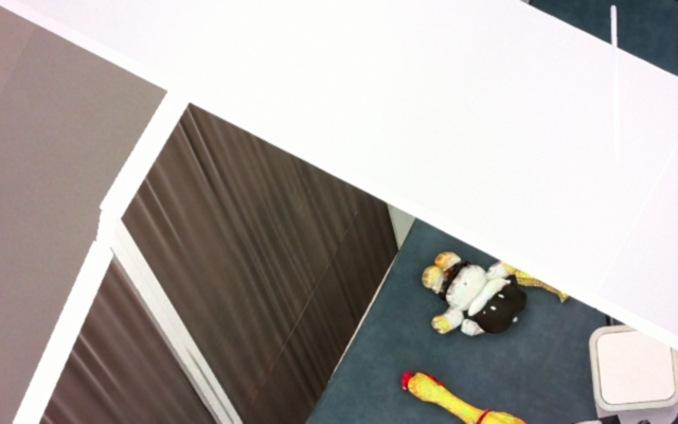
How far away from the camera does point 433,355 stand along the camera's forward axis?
4442mm

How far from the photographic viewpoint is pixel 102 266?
3.468 m

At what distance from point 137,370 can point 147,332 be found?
0.196 ft

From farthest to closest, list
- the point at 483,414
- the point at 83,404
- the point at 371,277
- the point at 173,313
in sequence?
the point at 371,277, the point at 483,414, the point at 173,313, the point at 83,404

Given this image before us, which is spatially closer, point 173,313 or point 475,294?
point 173,313

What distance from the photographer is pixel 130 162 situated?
11.477ft

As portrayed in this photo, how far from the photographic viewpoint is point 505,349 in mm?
4433

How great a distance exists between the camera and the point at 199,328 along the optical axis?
13.499ft

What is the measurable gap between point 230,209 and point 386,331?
575 mm

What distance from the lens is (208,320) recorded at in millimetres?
4141

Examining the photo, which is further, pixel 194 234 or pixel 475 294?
pixel 475 294

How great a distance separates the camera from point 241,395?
14.862 feet

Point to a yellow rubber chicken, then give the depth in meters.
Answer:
(444,399), 4.386 meters

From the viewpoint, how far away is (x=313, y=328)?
4.791 meters

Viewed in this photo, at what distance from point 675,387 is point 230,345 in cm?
71.6

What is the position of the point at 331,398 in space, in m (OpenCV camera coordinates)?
(-0.013, 0.304, 4.440)

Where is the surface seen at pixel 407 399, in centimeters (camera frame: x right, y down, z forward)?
(11.1, 30.5, 442.5)

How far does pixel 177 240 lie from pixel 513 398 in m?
0.831
